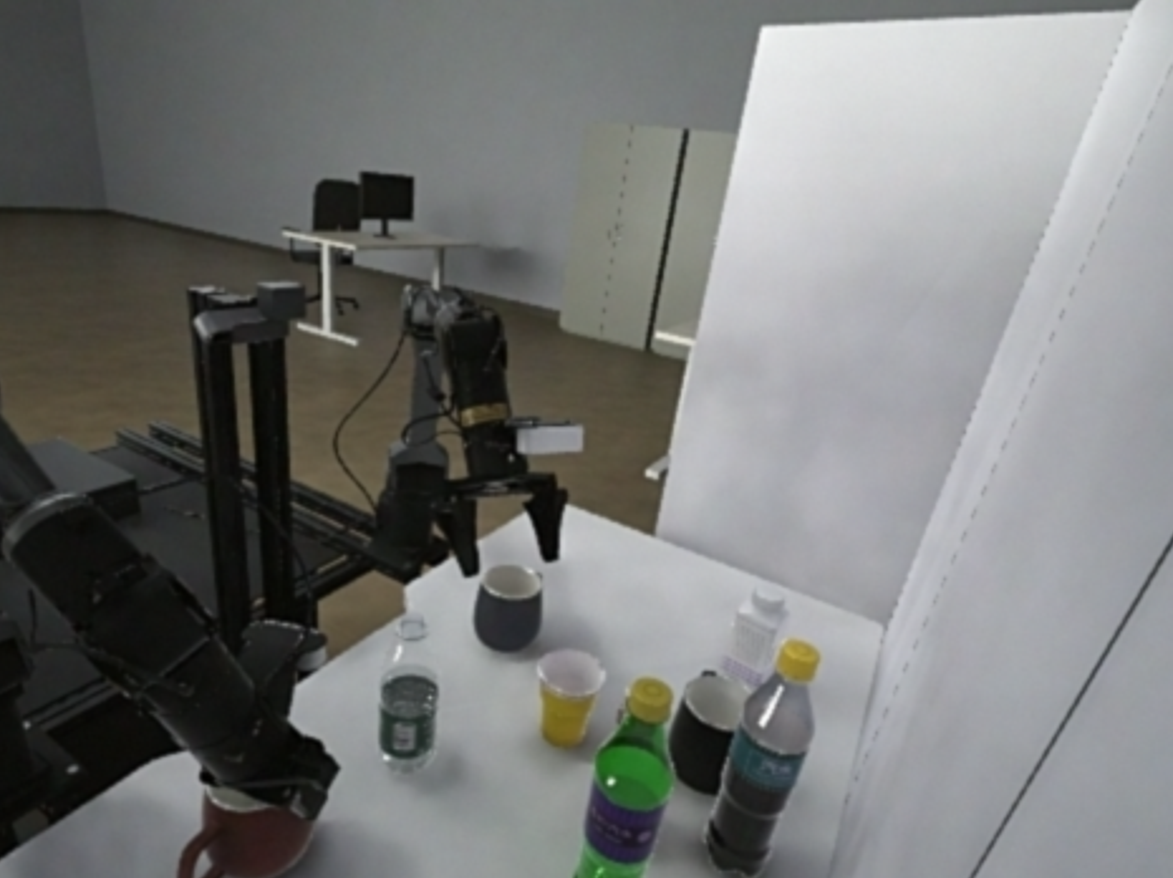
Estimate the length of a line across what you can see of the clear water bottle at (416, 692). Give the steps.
Physical span ≈ 6.0 cm
Opposite edges: (378, 691), (440, 693)
Apparent span = √((440 − 378)² + (693 − 691)²) = 62 px
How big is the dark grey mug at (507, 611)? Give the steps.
Physical span ≈ 11.8 cm
Opposite edges: (507, 565), (507, 653)
Apparent span = 653 − 565 = 88 px
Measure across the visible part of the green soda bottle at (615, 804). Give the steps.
Physical span ≈ 5.7 cm
Opposite edges: (587, 799), (663, 814)
Apparent span = √((663 − 587)² + (814 − 799)²) = 77 px
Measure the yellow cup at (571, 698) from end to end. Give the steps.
Physical span ≈ 10.3 cm
Opposite edges: (571, 649), (571, 746)
Apparent span = 746 − 649 = 97 px
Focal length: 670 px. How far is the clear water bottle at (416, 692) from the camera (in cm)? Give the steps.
Distance from the camera = focal length × physical span / apparent span = 670 × 6.0 / 62 = 64.8 cm
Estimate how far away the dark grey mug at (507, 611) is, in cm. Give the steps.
Distance from the camera = focal length × physical span / apparent span = 670 × 11.8 / 88 = 89.8 cm
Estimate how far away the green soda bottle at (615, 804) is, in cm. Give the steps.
Distance from the camera = focal length × physical span / apparent span = 670 × 5.7 / 77 = 49.6 cm
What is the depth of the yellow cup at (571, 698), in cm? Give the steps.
Distance from the camera = focal length × physical span / apparent span = 670 × 10.3 / 97 = 71.1 cm
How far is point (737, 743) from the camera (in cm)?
58.3
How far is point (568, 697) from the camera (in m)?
0.699
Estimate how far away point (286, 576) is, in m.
0.900
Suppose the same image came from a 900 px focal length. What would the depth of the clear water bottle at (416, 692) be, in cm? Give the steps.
Distance from the camera = focal length × physical span / apparent span = 900 × 6.0 / 62 = 87.1 cm
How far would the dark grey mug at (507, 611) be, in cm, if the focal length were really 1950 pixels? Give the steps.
Distance from the camera = focal length × physical span / apparent span = 1950 × 11.8 / 88 = 261.5 cm
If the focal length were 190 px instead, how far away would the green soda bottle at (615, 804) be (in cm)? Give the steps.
Distance from the camera = focal length × physical span / apparent span = 190 × 5.7 / 77 = 14.1 cm
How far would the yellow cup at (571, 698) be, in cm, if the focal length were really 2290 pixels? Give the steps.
Distance from the camera = focal length × physical span / apparent span = 2290 × 10.3 / 97 = 243.2 cm
